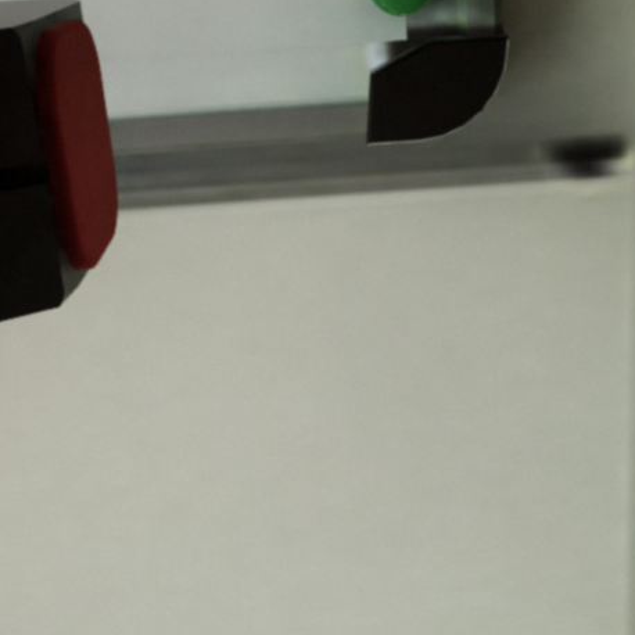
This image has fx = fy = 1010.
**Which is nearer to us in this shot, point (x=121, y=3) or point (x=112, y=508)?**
Point (x=121, y=3)

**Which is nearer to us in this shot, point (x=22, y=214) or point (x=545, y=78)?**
Point (x=22, y=214)

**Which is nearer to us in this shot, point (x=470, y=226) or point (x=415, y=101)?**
Point (x=415, y=101)

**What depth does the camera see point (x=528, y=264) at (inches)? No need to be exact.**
10 inches

